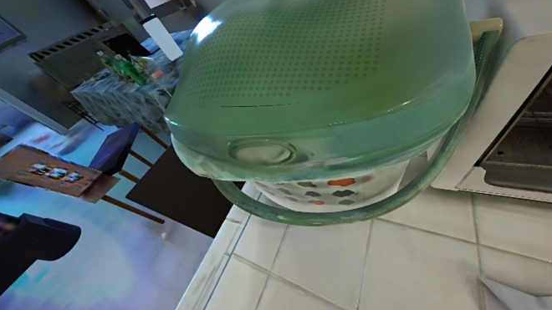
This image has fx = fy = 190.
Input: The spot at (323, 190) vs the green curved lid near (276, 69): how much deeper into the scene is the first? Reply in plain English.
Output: Estimated 0.063 metres.
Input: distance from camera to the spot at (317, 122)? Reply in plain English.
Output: Roughly 0.100 metres.
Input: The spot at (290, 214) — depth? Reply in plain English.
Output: I'd say 0.202 metres.
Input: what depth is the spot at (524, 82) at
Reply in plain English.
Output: Depth: 0.108 metres.
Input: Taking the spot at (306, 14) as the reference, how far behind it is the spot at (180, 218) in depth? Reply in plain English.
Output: Around 0.525 metres, I think.
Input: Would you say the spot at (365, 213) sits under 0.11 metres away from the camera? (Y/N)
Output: N
